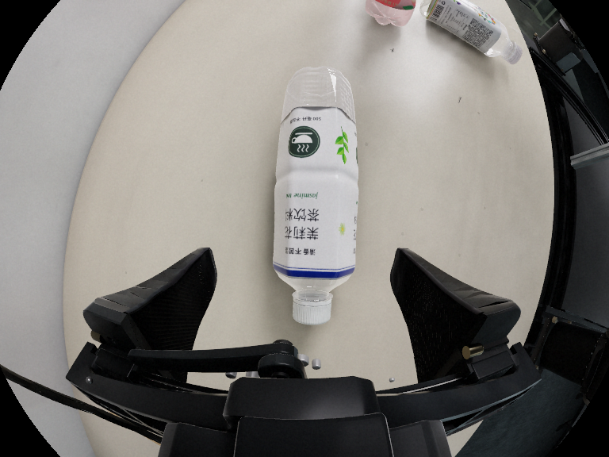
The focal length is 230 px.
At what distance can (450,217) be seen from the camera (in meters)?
0.207

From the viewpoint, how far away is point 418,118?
0.700 ft

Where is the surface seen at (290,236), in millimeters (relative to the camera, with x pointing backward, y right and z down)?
(-153, -9, 6)

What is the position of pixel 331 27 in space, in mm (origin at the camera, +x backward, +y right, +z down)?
(-224, 37, -268)

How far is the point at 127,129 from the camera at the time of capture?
22.5 cm

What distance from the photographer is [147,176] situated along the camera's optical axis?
221 mm

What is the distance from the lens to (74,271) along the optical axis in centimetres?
21.8

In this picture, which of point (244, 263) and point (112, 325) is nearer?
point (112, 325)

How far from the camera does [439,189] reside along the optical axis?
209 mm

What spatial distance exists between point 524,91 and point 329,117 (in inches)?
15.41

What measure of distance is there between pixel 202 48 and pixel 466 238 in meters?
0.409

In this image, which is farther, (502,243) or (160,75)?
(160,75)

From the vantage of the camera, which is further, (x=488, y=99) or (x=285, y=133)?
(x=488, y=99)

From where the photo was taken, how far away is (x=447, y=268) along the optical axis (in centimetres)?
20.4

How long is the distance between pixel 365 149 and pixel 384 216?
2.69 inches

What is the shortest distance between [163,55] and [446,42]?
1.393ft

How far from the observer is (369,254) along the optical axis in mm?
208
